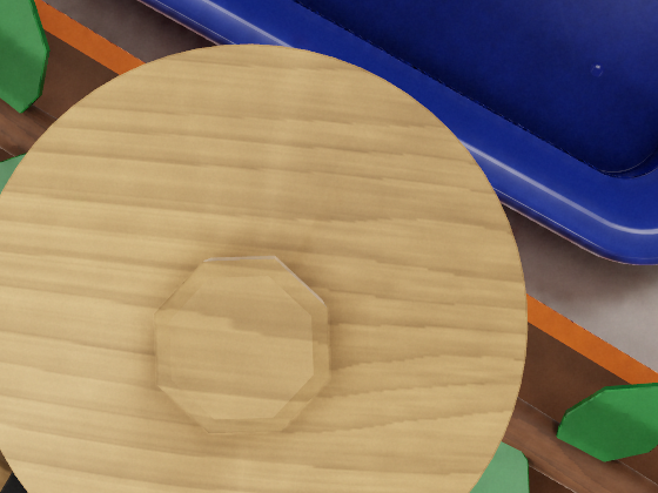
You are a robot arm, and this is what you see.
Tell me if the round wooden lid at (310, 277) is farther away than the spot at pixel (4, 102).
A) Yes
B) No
B
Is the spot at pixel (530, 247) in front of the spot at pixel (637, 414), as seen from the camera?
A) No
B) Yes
A
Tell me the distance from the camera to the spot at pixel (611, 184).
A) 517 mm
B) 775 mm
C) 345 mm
C
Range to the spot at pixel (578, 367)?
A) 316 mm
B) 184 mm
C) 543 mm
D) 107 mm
A
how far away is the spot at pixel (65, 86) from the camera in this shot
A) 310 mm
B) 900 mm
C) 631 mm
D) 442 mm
A
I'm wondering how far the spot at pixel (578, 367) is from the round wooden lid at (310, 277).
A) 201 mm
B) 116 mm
A
